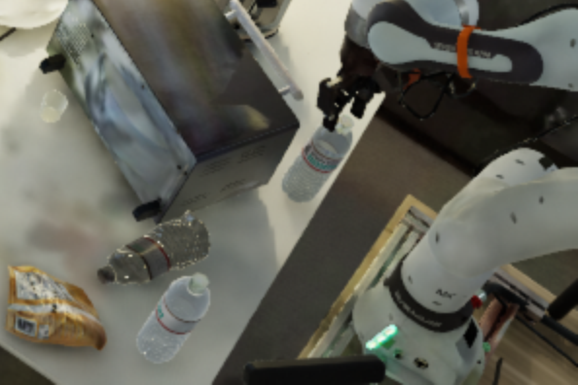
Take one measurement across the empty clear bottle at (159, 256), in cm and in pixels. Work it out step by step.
Physical span ≈ 6.9 cm
Edges: (149, 233), (167, 272)
Span in the image = √((167 - 149)² + (272 - 233)²) = 43 px
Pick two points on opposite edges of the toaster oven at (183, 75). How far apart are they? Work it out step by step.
Physical span ≈ 30.6 cm
Edges: (95, 131), (257, 29)
Span in the image = √((257 - 95)² + (131 - 29)²) = 191 px
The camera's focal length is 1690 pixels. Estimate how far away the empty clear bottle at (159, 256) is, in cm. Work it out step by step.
Distance = focal length × physical span / span in the image = 1690 × 6.9 / 43 = 271.2 cm
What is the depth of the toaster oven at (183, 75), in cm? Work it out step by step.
Distance = focal length × physical span / span in the image = 1690 × 30.6 / 191 = 270.8 cm
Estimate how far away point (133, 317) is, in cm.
253.6
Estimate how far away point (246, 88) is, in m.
2.594
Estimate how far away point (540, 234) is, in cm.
229.3
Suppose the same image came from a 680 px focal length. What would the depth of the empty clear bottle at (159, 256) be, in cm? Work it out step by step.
Distance = focal length × physical span / span in the image = 680 × 6.9 / 43 = 109.1 cm
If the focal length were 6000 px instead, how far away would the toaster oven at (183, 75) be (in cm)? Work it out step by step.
Distance = focal length × physical span / span in the image = 6000 × 30.6 / 191 = 961.3 cm
